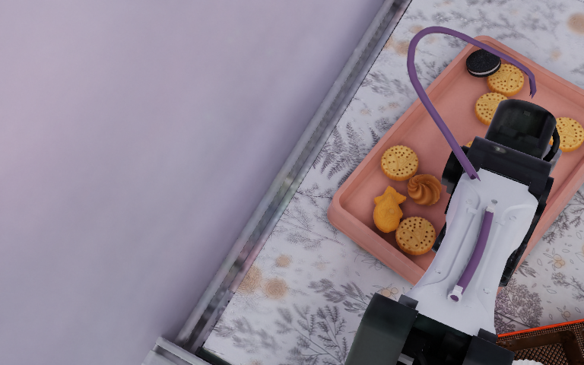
1. For this image, determine the depth of the point at 494,165. Answer in centimetres.
60.5
2. Say how far the swirl cookie at 418,187 is from the orange fish shaped cookie at 388,217. Answer in centimetres.
5.9
3. Give the depth of the orange fish shaped cookie at 388,217 relative to the camera. Answer in centimetres.
93.9
4. What's the distance from my viewpoint to the round cookie at 506,85 (centimetres)?
102.2
